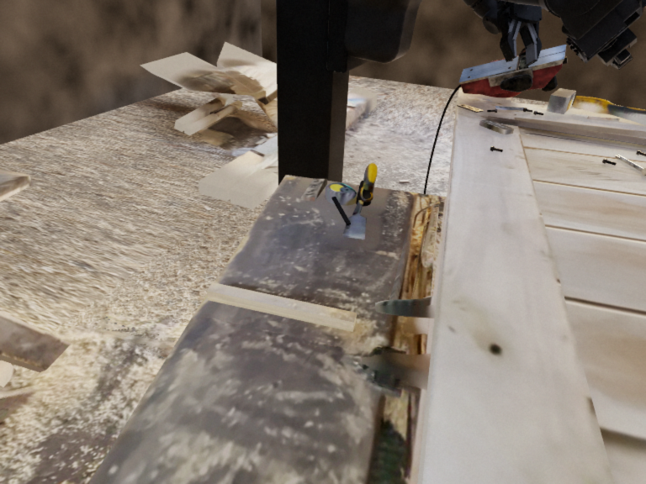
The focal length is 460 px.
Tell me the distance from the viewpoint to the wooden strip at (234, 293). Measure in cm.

approx. 80.1 centimeters

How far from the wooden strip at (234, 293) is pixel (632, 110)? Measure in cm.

approx. 106.3 centimeters

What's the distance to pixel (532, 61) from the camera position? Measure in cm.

approx. 106.3 centimeters

